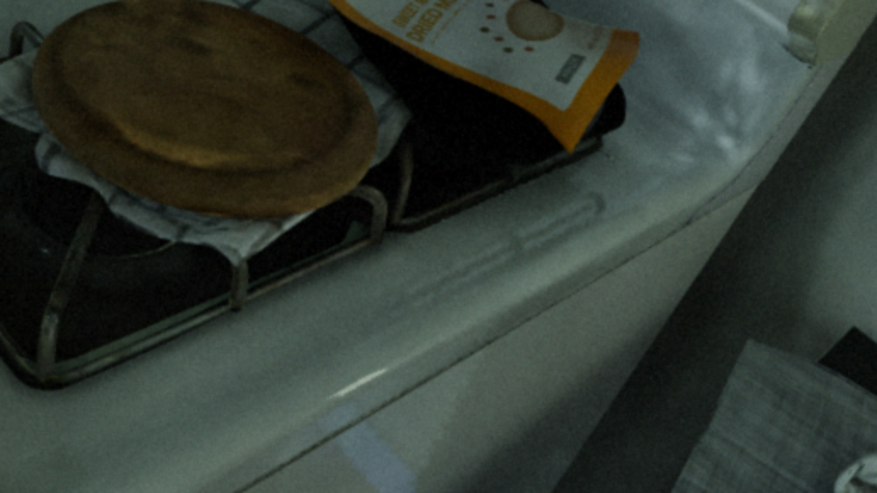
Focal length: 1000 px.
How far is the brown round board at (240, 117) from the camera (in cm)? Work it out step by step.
Actual size ≈ 17.9 cm
Edges: (33, 58), (373, 155)
Apparent size = √((373 - 33)² + (155 - 58)²) = 354 px
Depth = focal length · actual size / apparent size = 1000 · 17.9 / 354 = 50.6 cm
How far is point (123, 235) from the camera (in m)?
0.511
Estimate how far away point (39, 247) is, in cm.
51.0
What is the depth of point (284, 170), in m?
0.501
